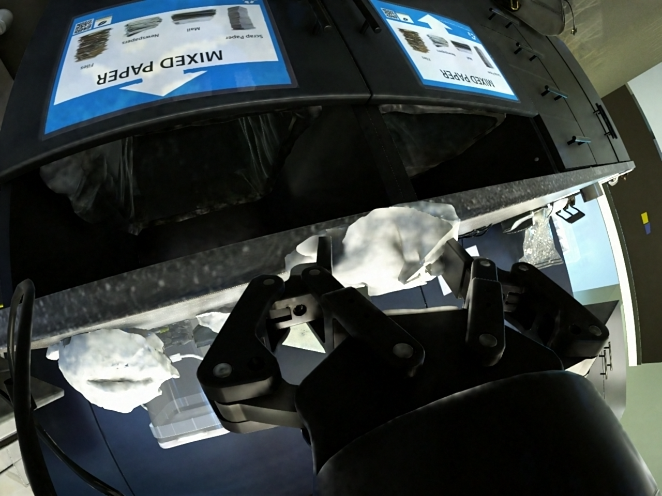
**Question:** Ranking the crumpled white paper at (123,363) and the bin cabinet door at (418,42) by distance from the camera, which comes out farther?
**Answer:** the bin cabinet door

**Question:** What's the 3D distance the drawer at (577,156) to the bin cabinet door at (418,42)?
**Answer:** ~50.8 centimeters

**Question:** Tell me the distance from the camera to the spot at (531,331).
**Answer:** ~10.6 centimeters

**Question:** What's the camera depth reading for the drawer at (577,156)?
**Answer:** ~54.2 centimeters

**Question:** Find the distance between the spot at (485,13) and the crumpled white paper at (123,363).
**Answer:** ~108.4 centimeters

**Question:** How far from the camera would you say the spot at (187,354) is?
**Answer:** ~51.7 centimeters

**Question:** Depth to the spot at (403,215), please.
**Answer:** ~14.0 centimeters

